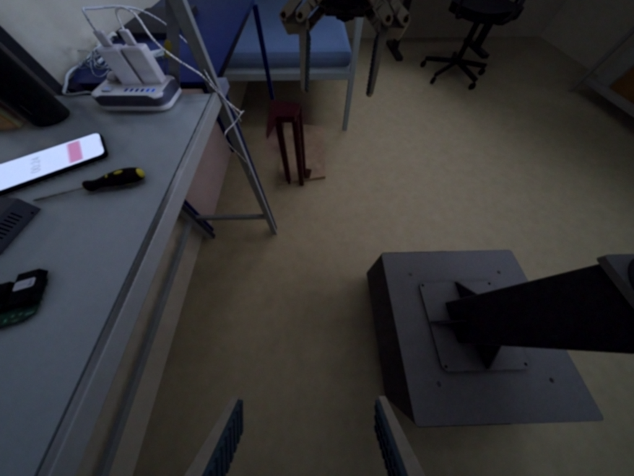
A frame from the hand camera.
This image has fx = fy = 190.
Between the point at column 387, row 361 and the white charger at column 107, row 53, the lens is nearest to the white charger at column 107, row 53.
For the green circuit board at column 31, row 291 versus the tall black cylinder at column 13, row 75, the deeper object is the tall black cylinder.
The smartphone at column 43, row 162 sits 30.9 cm from the camera.
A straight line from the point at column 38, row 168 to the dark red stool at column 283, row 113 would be 75.9 cm long.
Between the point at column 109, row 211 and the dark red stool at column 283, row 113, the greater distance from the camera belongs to the dark red stool at column 283, row 113.
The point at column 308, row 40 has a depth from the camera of 21.6 cm.
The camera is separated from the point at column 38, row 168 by 30.2 cm.
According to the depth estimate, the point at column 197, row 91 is 100.4 cm from the camera.
